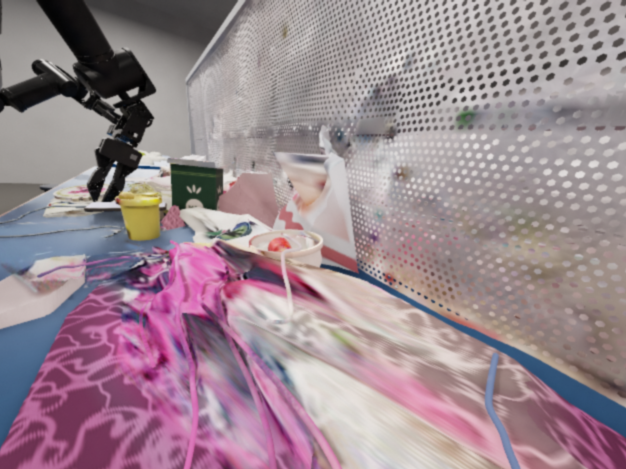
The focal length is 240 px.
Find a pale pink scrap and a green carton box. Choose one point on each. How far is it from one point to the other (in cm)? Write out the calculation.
Pale pink scrap: at (37, 294), depth ≈ 28.0 cm
Green carton box: at (187, 185), depth ≈ 58.1 cm
Gap across the image ≈ 20.0 cm
Depth gap = 58.1 - 28.0 = 30.1 cm
Straight-line distance = √(gap across the image² + depth gap²) = √(20.0² + 30.1²) = 36.1 cm
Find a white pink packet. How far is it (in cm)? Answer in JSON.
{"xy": [314, 180], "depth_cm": 43.6}
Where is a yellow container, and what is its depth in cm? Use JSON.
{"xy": [136, 223], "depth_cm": 46.0}
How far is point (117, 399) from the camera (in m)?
0.178
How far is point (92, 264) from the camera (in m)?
0.366
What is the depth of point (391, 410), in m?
0.156
